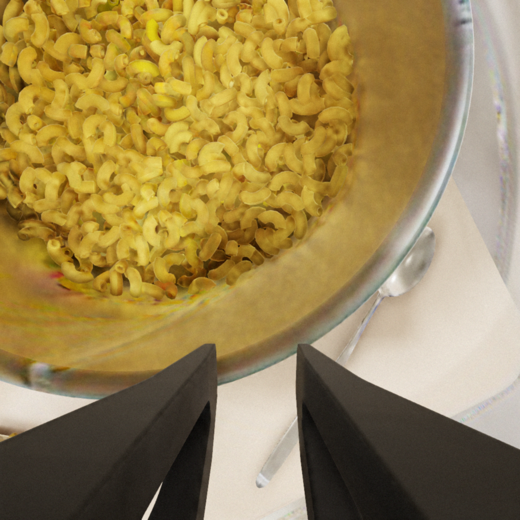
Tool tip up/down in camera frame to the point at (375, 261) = Up.
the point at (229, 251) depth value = 198 mm.
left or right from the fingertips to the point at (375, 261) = Right.
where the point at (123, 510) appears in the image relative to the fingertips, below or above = Below.
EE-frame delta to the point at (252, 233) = Left: 3 mm / up: 2 mm / forward: 105 mm.
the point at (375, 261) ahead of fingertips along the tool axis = 26 mm.
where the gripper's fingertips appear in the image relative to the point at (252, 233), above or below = Below.
